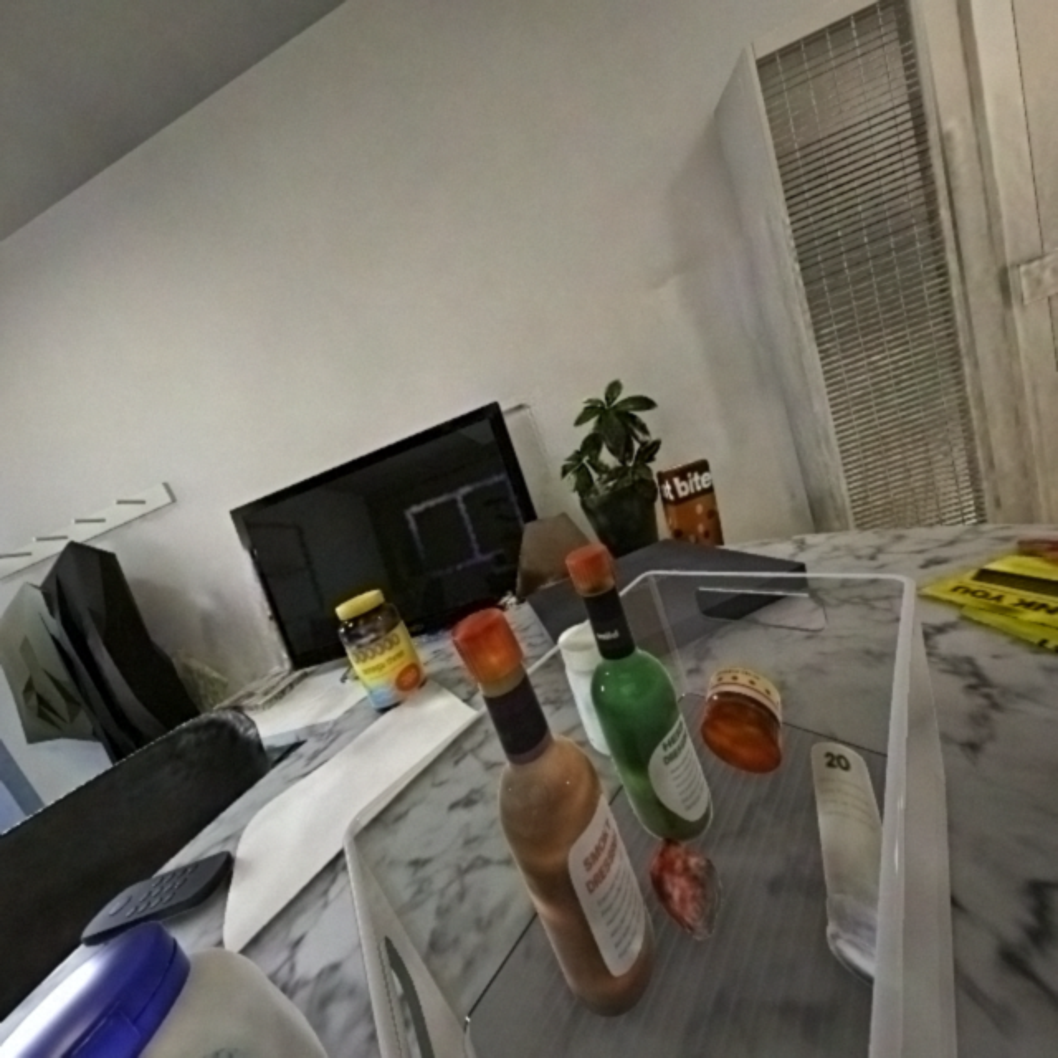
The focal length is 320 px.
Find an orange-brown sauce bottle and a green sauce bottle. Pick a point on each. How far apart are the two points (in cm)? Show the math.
Orange-brown sauce bottle: pixel (589, 863), depth ≈ 12.8 cm
Green sauce bottle: pixel (629, 695), depth ≈ 17.4 cm
Offset across the image ≈ 5.4 cm
Depth offset = 17.4 - 12.8 = 4.6 cm
Straight-line distance = sqrt(offset across the image^2 + depth offset^2) = sqrt(5.4^2 + 4.6^2) = 7.1 cm
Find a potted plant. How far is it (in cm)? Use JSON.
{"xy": [612, 521], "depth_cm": 75.4}
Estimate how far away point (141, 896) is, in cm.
27.1
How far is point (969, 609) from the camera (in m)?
0.272
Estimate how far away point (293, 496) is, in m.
1.014
